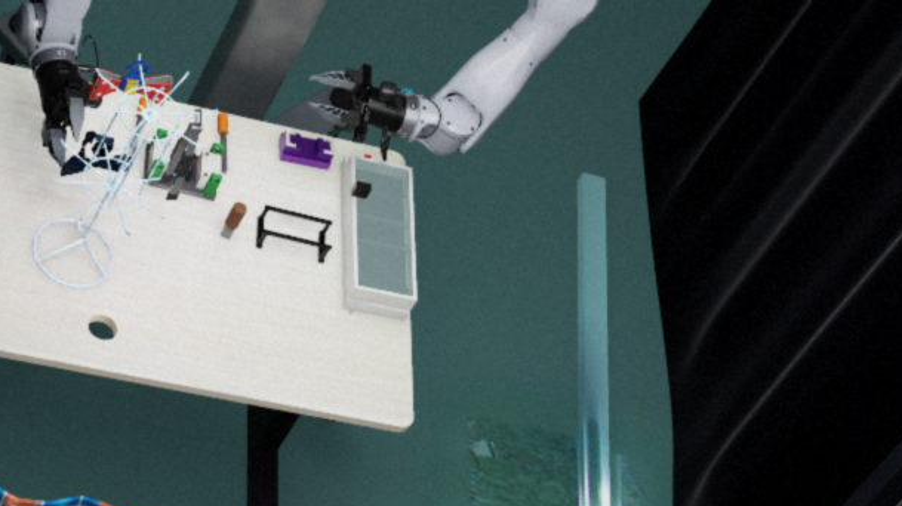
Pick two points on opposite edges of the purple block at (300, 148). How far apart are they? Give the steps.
Physical size ~ 9.9 cm
Opposite edges: (278, 144), (333, 155)
Apparent size = sqrt((333 - 278)**2 + (155 - 144)**2) = 56 px
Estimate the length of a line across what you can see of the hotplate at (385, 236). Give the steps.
Physical size ~ 13.0 cm
Opposite edges: (341, 238), (414, 236)
Apparent size = sqrt((414 - 341)**2 + (238 - 236)**2) = 73 px
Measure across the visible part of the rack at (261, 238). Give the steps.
Physical size ~ 12.7 cm
Opposite edges: (256, 225), (325, 241)
Apparent size = sqrt((325 - 256)**2 + (241 - 225)**2) = 71 px
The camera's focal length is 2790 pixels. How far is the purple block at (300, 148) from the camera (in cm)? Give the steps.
Depth = focal length * physical size / apparent size = 2790 * 9.9 / 56 = 493.2 cm
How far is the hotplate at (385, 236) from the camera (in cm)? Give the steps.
Depth = focal length * physical size / apparent size = 2790 * 13.0 / 73 = 496.8 cm
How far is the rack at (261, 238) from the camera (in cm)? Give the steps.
Depth = focal length * physical size / apparent size = 2790 * 12.7 / 71 = 499.1 cm
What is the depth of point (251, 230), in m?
4.86
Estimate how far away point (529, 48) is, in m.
4.74
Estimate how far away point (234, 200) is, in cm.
487.7
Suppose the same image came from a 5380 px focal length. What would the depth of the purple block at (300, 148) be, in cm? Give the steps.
Depth = focal length * physical size / apparent size = 5380 * 9.9 / 56 = 951.1 cm
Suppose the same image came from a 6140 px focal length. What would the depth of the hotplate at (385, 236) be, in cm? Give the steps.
Depth = focal length * physical size / apparent size = 6140 * 13.0 / 73 = 1093.4 cm
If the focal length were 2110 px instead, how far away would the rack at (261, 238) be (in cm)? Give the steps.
Depth = focal length * physical size / apparent size = 2110 * 12.7 / 71 = 377.4 cm
